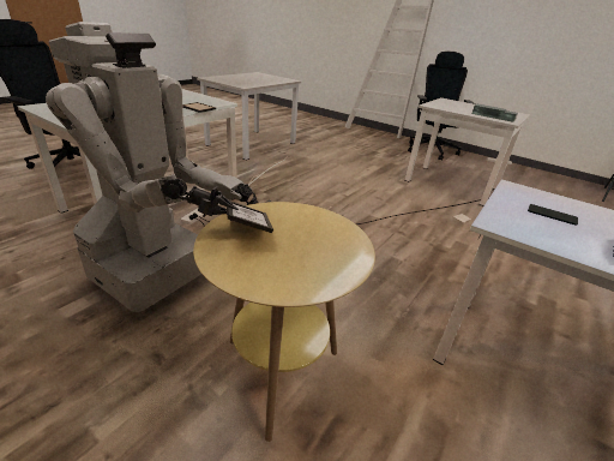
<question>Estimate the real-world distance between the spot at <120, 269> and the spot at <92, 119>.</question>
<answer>Roughly 0.73 meters in a straight line.</answer>
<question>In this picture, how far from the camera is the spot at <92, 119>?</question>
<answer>Close to 1.34 meters.</answer>
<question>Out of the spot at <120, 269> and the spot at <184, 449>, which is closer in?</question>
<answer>Going with the spot at <184, 449>.</answer>
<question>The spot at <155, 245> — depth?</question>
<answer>The spot at <155, 245> sits about 1.81 meters away.</answer>
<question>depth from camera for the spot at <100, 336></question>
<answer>Roughly 1.68 meters from the viewpoint.</answer>
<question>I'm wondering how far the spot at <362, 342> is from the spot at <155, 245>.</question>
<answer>roughly 1.18 meters</answer>
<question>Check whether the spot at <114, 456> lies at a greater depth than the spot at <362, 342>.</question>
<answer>No</answer>
